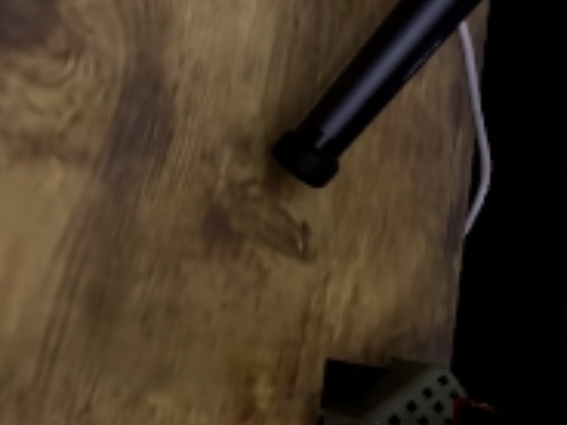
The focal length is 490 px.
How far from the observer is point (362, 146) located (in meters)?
0.228

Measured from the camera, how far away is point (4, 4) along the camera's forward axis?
11.5cm

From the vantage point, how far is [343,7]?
227mm

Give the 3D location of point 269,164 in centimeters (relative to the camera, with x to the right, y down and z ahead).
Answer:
(-1.0, -1.6, 18.6)

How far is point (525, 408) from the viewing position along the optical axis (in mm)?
1149

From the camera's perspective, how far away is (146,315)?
0.456 ft

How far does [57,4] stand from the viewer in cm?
12.7

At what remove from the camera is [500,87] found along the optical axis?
127.0 centimetres

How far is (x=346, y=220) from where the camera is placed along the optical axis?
0.707 feet

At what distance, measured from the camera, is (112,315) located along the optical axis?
130 mm

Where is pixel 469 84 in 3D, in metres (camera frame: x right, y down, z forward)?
(0.075, -0.060, 0.294)
